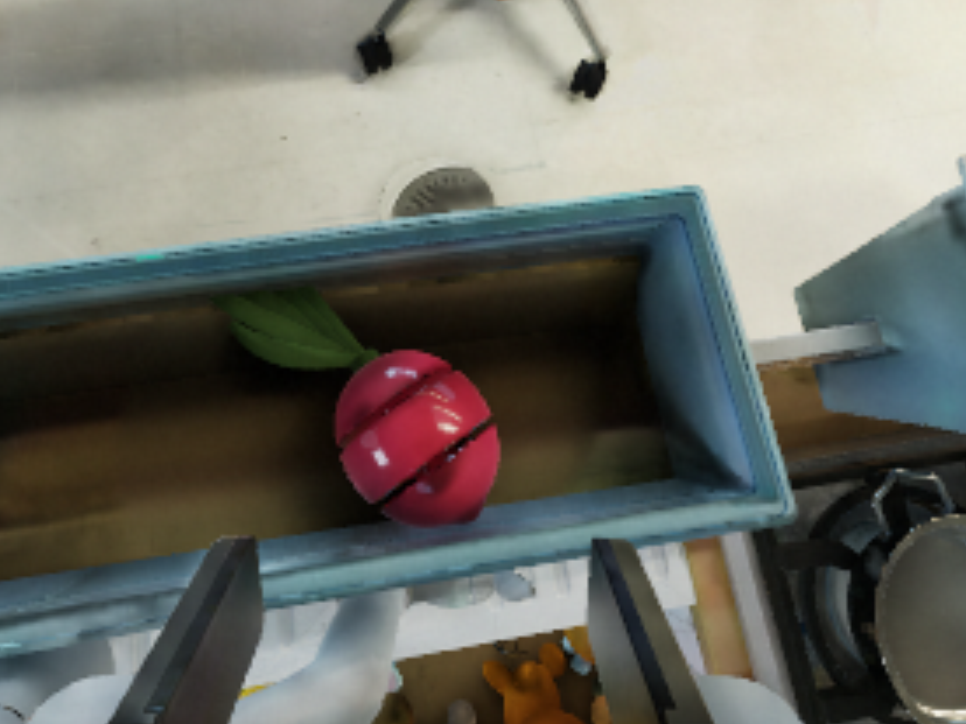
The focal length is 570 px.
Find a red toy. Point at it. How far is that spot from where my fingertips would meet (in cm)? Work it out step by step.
Where the fingertips would meet: at (424, 566), depth ≈ 11.3 cm
Red toy: at (390, 435), depth ≈ 16.0 cm
Ahead = object depth - fingertip depth = 16.0 - 11.3 = 4.7 cm
Right of the fingertips ≈ -1.2 cm
Down from the fingertips ≈ -1.5 cm
Total distance = √(ahead² + right² + down²) = √(4.7² + (-1.2)² + (-1.5)²) = 5.1 cm
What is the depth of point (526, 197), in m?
0.992
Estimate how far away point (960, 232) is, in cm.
19.6
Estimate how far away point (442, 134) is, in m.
1.018
